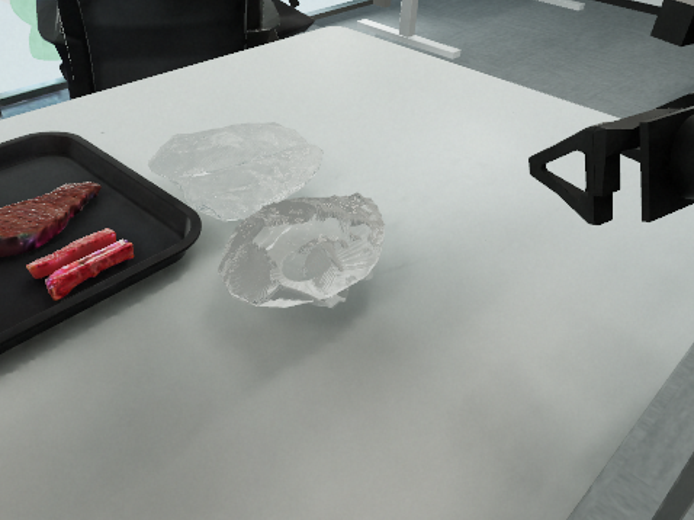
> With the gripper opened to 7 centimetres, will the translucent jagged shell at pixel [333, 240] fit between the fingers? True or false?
false
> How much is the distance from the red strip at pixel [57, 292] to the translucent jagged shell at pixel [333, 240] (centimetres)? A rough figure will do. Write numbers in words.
twenty-four centimetres
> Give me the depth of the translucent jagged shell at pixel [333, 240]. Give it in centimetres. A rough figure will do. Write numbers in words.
fifty-two centimetres
